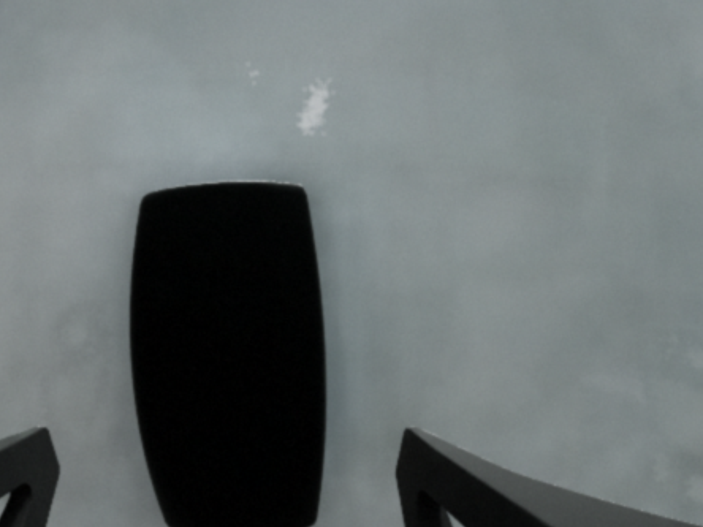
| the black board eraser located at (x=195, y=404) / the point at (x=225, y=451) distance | 0.6 inches |
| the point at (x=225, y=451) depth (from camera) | 4.0 inches |
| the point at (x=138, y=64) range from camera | 5.6 inches |
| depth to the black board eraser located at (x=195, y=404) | 3.9 inches |
